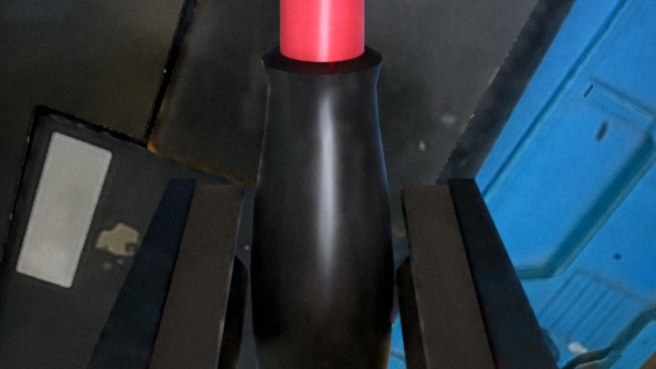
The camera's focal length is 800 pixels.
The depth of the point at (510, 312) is 101 mm.
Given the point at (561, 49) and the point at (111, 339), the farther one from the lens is the point at (561, 49).
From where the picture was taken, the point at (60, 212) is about 237 mm away.
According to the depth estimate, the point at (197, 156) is 225 mm from the camera.
